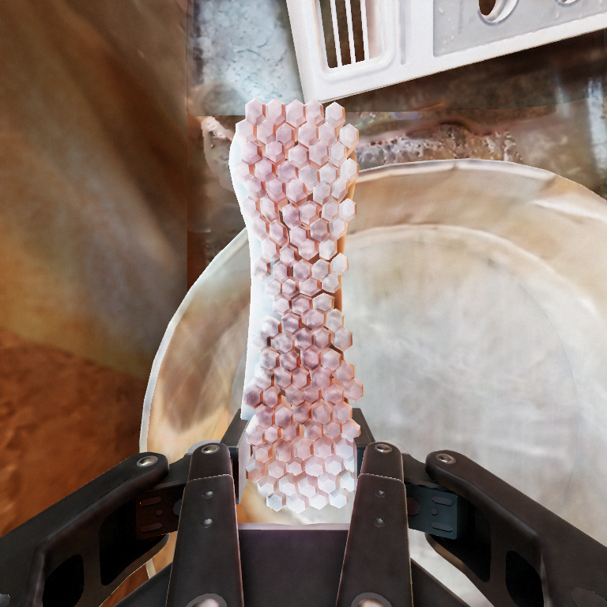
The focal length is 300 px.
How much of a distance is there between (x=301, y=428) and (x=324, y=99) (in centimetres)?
25.0

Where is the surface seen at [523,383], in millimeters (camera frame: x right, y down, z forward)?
(189, 69, 258)

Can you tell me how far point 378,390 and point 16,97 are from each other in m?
0.31

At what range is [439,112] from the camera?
30.3 cm

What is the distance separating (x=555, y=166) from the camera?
29.4 centimetres

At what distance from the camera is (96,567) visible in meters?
0.07

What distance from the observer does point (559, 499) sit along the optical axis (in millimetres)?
255

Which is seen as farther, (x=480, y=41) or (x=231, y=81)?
(x=231, y=81)

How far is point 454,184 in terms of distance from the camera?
205 millimetres

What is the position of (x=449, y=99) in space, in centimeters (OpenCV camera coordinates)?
(14.7, -20.5, 30.3)

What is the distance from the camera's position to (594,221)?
199 millimetres

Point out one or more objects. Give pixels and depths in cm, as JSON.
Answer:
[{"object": "pink scrub brush", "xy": [299, 326], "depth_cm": 11.5}]

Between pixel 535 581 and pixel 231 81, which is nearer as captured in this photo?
pixel 535 581

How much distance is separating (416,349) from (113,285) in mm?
246

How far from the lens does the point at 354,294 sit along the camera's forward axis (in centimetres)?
26.6

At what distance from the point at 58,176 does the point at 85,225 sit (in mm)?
31

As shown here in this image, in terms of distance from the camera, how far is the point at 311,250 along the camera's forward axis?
115 mm

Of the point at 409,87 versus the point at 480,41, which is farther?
the point at 409,87
